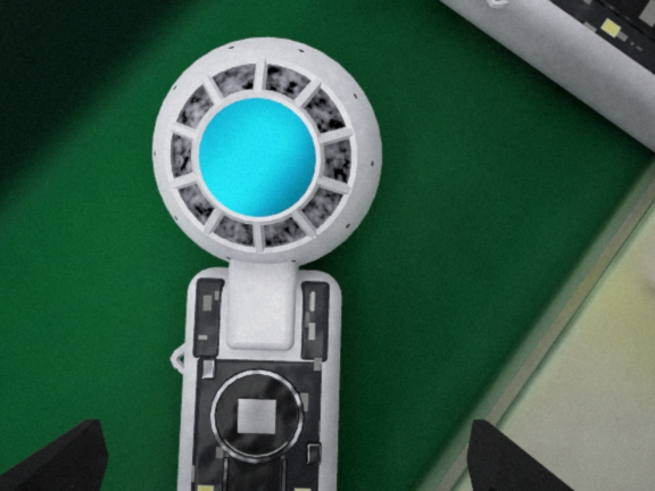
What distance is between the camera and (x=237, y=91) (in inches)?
4.53

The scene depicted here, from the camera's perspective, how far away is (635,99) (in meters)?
0.159

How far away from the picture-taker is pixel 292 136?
111mm

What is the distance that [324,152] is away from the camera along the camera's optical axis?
118mm

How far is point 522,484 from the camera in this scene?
0.297ft

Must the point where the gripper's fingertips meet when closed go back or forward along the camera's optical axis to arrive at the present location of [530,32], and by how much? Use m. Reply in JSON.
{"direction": "forward", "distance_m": 0.043}

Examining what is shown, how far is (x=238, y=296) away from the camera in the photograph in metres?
0.128

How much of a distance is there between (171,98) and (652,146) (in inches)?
6.43

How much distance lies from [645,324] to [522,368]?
0.134ft

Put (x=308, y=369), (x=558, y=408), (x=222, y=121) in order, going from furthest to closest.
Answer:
(x=558, y=408)
(x=308, y=369)
(x=222, y=121)

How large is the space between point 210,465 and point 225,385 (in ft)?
0.071

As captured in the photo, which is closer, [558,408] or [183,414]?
[183,414]

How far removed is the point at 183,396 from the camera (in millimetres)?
132

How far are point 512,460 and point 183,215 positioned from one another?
9.3 cm

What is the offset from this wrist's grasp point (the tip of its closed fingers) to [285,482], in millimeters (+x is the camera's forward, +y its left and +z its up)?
(8, 1, -15)

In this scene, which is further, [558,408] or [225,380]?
[558,408]

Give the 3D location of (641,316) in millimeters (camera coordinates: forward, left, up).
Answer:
(158, -102, -23)

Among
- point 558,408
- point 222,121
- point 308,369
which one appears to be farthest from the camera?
point 558,408

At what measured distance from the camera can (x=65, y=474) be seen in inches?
3.88

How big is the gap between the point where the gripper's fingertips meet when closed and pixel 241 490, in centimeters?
2.3

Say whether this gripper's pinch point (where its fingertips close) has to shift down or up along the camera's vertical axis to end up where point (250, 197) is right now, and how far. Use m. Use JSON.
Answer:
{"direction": "up", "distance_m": 0.059}

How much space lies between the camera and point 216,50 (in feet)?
0.399

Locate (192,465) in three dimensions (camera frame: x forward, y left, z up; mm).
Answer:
(127, 37, -59)

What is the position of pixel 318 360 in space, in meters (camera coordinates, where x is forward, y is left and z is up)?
(0.130, 0.003, -0.032)

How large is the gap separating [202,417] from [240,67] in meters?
0.092
